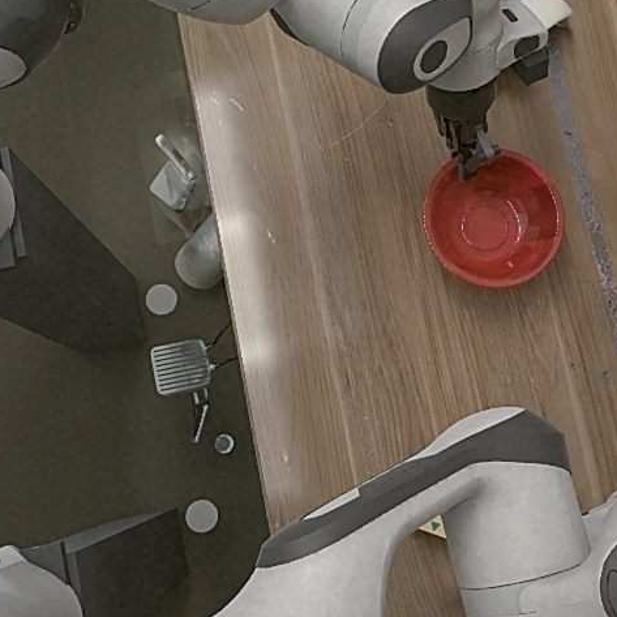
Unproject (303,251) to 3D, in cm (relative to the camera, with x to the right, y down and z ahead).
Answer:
(-0.6, -7.1, 114.0)

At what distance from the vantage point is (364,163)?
1.158m

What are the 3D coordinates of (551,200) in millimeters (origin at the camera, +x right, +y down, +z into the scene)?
(282, -126, 1050)

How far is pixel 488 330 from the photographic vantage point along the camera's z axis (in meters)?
1.125

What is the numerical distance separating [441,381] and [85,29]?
54.74 inches

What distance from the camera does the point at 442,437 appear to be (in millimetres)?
627

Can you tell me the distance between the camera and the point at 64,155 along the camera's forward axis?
81.02 inches

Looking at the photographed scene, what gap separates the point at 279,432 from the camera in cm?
110.5

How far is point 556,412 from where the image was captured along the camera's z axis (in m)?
1.110

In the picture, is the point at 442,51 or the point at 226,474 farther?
the point at 226,474

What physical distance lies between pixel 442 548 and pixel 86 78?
56.63 inches

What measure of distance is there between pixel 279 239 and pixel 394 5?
418 millimetres

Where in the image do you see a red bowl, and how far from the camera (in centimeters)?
(518, 195), 108.8 centimeters

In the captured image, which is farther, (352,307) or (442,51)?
(352,307)

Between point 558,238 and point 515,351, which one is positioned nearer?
point 558,238

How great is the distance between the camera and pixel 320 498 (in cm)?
109.3

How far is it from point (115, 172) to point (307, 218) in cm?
101.7

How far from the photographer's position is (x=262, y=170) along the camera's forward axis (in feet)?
3.792
